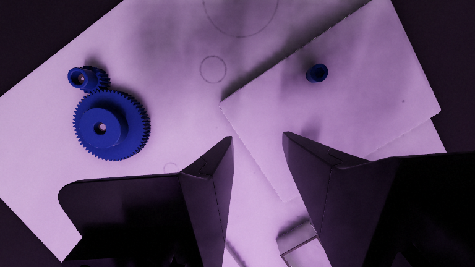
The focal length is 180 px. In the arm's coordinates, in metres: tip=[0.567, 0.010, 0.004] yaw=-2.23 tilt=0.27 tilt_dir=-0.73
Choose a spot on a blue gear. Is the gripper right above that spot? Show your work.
Blue gear: at (98, 83)
Where the gripper would land: (252, 132)
Offset right in the image ≈ -0.123 m
Offset up in the image ≈ 0.051 m
Image right, in the arm's axes = (cos(yaw), sin(yaw)) = (cos(-2.23), sin(-2.23)) = (-0.612, -0.790)
Image up, in the arm's axes = (-sin(yaw), cos(yaw)) = (0.790, -0.612)
Move = offset right · image right + offset up · image up = -0.123 · (-0.612, -0.790) + 0.051 · (0.790, -0.612) = (0.116, 0.066) m
Target = tip + move = (0.567, 0.010) + (0.116, 0.066) = (0.683, 0.076) m
Distance to move = √(0.116² + 0.066²) = 0.133 m
Lined up (within 0.02 m)? 0.133 ≥ 0.02, so no
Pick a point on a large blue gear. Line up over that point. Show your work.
Large blue gear: at (98, 105)
Where the gripper would land: (252, 132)
Offset right in the image ≈ -0.128 m
Offset up in the image ≈ 0.033 m
Image right, in the arm's axes = (cos(yaw), sin(yaw)) = (cos(-2.23), sin(-2.23)) = (-0.612, -0.790)
Image up, in the arm's axes = (-sin(yaw), cos(yaw)) = (0.790, -0.612)
Move = offset right · image right + offset up · image up = -0.128 · (-0.612, -0.790) + 0.033 · (0.790, -0.612) = (0.104, 0.081) m
Target = tip + move = (0.567, 0.010) + (0.104, 0.081) = (0.671, 0.091) m
Distance to move = √(0.104² + 0.081²) = 0.132 m
Lined up already (within 0.02 m)? 0.132 ≥ 0.02, so no
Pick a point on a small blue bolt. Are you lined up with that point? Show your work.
Small blue bolt: at (316, 76)
Where the gripper would land: (252, 132)
Offset right in the image ≈ 0.049 m
Offset up in the image ≈ 0.039 m
Image right, in the arm's axes = (cos(yaw), sin(yaw)) = (cos(-2.23), sin(-2.23)) = (-0.612, -0.790)
Image up, in the arm's axes = (-sin(yaw), cos(yaw)) = (0.790, -0.612)
Move = offset right · image right + offset up · image up = 0.049 · (-0.612, -0.790) + 0.039 · (0.790, -0.612) = (0.001, -0.063) m
Target = tip + move = (0.567, 0.010) + (0.001, -0.063) = (0.568, -0.053) m
Distance to move = √(0.001² + (-0.063)²) = 0.063 m
Lined up (within 0.02 m)? 0.063 ≥ 0.02, so no
